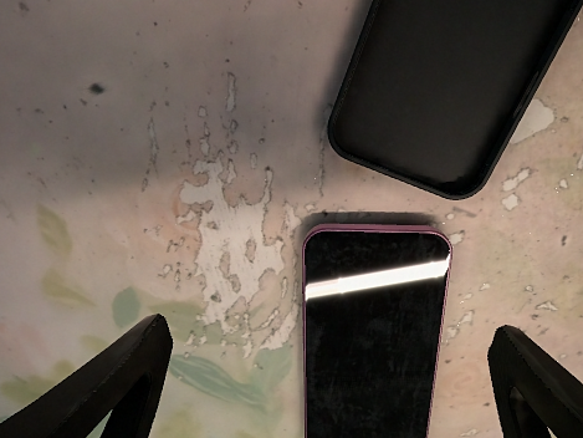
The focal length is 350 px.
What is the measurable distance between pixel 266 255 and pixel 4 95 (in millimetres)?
144

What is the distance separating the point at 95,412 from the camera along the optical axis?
0.073 metres

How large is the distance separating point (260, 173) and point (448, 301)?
0.386 ft

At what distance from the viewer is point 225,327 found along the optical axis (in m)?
0.199

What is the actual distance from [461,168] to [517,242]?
0.049 meters

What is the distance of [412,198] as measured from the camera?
16.5 centimetres

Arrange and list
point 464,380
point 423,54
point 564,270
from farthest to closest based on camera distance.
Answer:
point 464,380, point 564,270, point 423,54

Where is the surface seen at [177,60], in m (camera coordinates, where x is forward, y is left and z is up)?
(0.160, 0.050, 0.070)

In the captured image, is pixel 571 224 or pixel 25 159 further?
pixel 25 159

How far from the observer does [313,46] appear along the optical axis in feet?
0.496

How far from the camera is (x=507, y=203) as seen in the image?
0.523 feet

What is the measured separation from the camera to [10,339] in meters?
0.219

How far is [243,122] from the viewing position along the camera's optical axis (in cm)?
16.5

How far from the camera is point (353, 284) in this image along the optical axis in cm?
17.0

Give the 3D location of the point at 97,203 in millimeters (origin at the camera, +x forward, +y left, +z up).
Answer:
(186, 97, 8)

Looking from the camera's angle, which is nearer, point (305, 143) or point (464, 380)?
point (305, 143)

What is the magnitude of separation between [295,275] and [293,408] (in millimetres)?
88

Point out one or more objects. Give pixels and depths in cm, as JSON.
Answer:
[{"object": "black phone case", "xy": [481, 13], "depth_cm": 13.6}]
